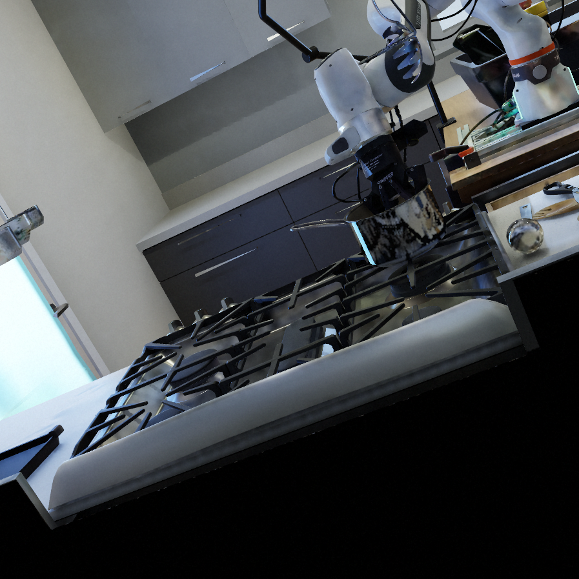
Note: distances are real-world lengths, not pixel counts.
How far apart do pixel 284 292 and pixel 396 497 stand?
0.636 metres

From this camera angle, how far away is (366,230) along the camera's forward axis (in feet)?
4.457

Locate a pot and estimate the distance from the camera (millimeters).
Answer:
(420, 214), 1339 millimeters

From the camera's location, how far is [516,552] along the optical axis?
106.8 cm

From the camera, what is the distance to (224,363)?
1.325 m

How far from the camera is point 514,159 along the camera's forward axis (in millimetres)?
1945

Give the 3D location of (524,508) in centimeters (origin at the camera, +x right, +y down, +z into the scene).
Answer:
(32.2, 30.0, 104.2)

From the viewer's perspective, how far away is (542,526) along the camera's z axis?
3.439ft

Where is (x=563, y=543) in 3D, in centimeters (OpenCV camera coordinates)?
(38.0, 35.2, 105.4)

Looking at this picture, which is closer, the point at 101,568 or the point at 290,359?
the point at 101,568

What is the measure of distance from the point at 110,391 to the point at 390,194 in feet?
2.406

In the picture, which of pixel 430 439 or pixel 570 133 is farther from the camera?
pixel 570 133

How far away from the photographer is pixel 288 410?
3.510 feet

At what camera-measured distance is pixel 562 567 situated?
106.8 centimetres

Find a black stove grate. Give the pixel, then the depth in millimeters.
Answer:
[448, 219], 1521 millimeters

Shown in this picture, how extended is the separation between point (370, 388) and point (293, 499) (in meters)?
0.194

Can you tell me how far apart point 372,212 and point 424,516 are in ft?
1.971

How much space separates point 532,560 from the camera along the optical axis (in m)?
1.069

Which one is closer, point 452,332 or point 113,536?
point 452,332
